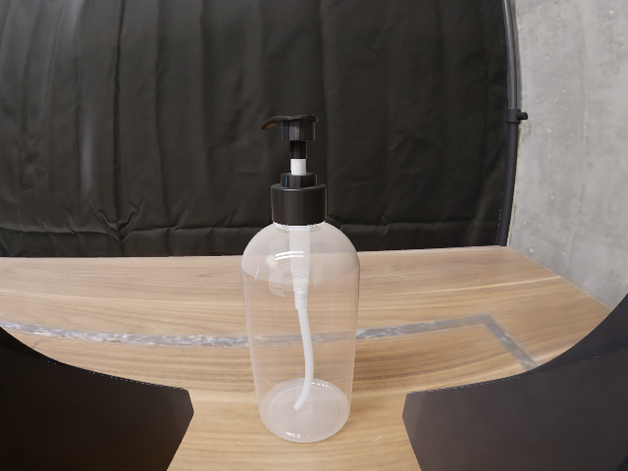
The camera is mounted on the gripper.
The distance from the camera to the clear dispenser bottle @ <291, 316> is 0.156 meters.
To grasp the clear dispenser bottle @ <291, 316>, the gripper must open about 0.064 meters.
